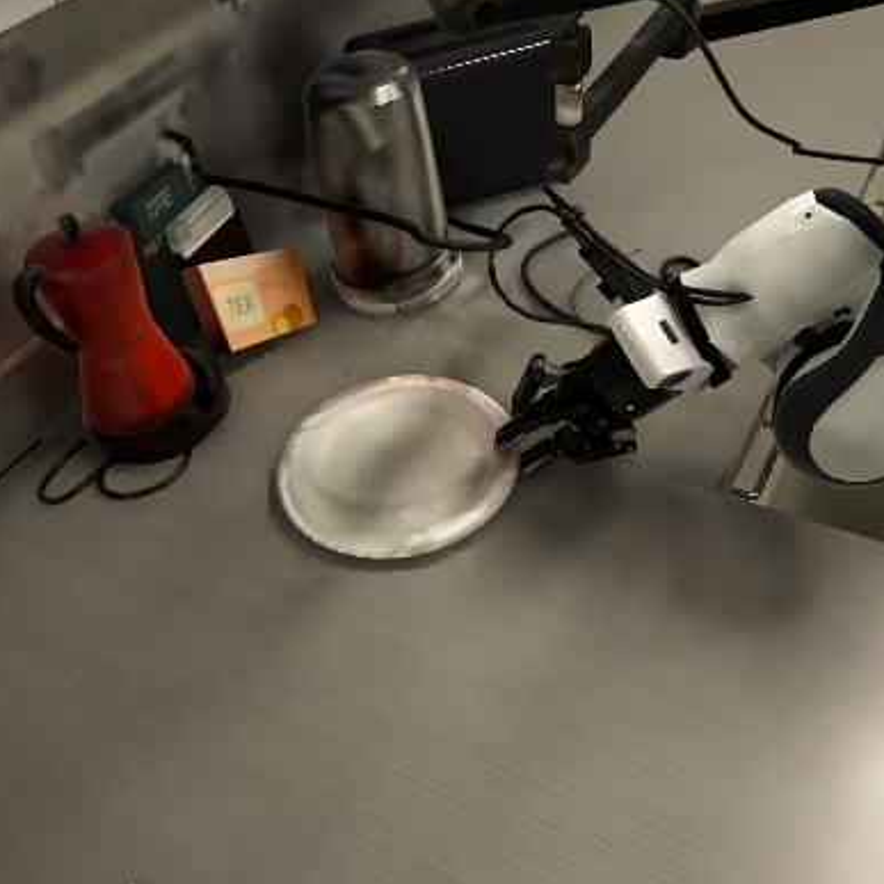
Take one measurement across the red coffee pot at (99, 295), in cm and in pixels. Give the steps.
Actual size ≈ 20.5 cm
Edge pixels: (54, 231), (145, 431)
Size in the image = √((145 − 54)² + (431 − 231)²) = 220 px
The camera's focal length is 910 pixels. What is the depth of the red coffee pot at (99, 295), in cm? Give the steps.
Distance = focal length × actual size ÷ size in the image = 910 × 20.5 ÷ 220 = 84.8 cm
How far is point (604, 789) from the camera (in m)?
0.636
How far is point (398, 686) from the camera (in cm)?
71.3
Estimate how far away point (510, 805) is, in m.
0.636
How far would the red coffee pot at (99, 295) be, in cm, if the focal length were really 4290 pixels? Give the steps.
Distance = focal length × actual size ÷ size in the image = 4290 × 20.5 ÷ 220 = 399.8 cm
